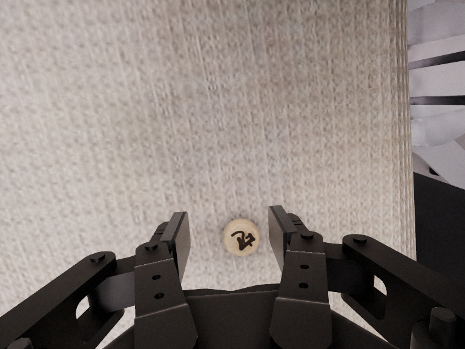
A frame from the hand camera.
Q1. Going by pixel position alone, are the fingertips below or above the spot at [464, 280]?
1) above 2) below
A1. 1

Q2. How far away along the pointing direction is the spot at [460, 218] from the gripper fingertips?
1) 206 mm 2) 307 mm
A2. 1

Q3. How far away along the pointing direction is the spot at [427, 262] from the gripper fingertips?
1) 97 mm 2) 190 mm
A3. 2

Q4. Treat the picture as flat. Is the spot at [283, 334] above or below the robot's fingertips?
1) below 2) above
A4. 1

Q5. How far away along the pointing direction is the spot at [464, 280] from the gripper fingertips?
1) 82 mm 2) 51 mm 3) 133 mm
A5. 3

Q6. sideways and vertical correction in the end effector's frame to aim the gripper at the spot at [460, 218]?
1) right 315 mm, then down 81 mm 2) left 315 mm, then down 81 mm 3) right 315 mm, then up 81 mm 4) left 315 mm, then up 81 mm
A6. 1

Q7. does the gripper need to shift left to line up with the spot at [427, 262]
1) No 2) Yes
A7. 1

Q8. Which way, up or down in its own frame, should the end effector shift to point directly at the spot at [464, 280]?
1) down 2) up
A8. 1

